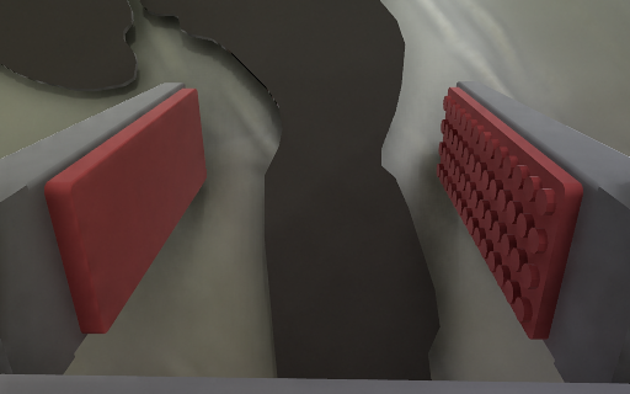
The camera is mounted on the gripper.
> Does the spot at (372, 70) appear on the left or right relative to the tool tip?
right
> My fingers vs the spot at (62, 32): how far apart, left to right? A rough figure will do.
left: 0.07 metres
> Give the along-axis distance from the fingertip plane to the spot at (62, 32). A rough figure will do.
0.02 metres
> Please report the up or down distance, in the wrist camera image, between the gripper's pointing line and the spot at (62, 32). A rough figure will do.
up: 0.02 metres
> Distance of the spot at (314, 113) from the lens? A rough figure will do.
0.11 metres
